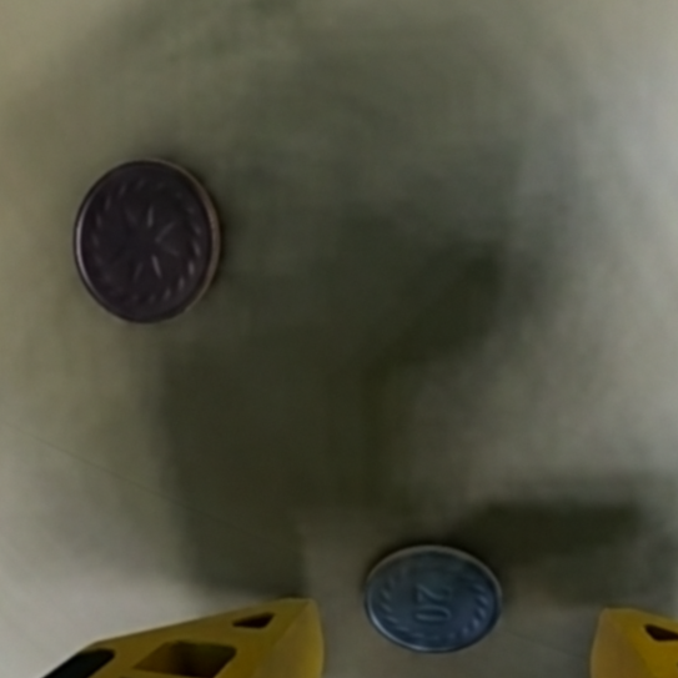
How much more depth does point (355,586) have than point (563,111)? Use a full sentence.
The extra depth of point (355,586) over point (563,111) is 2.7 centimetres.
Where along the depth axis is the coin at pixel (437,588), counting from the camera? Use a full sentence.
The camera sees the coin at pixel (437,588) at a depth of 9.2 centimetres.
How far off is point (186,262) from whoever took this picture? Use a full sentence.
Point (186,262) appears at a camera distance of 8.4 centimetres.
